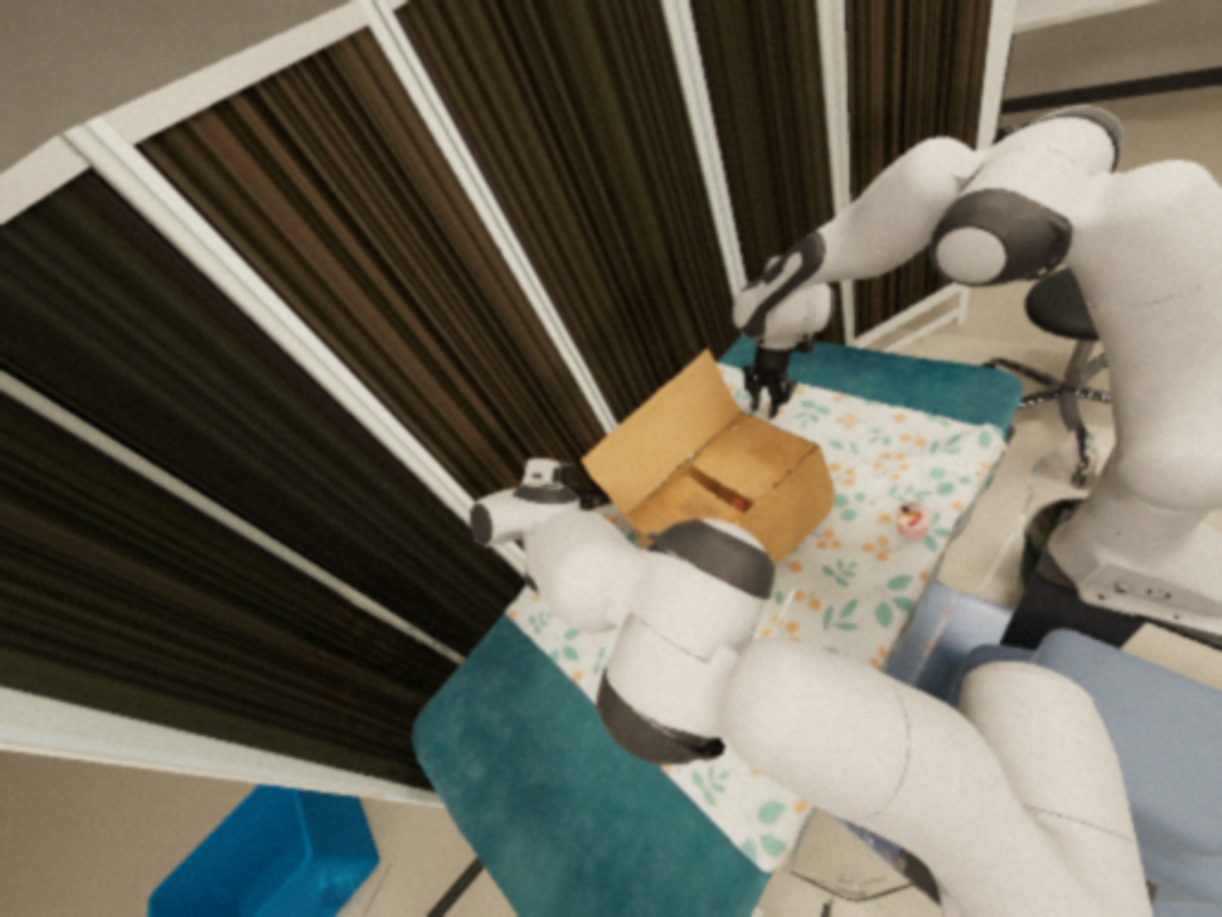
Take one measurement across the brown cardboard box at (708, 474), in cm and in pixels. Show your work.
Physical span: about 41.2 cm
Endpoints: (639, 406), (787, 553)
Span in pixels = sqrt((787 - 639)^2 + (553 - 406)^2) = 209 px
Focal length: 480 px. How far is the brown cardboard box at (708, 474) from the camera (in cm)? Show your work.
Distance = focal length * physical span / span in pixels = 480 * 41.2 / 209 = 94.6 cm
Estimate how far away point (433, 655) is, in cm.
158.7
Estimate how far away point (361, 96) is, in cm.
90.4
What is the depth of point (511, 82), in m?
1.038
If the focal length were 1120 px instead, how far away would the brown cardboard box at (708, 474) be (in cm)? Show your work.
Distance = focal length * physical span / span in pixels = 1120 * 41.2 / 209 = 220.8 cm
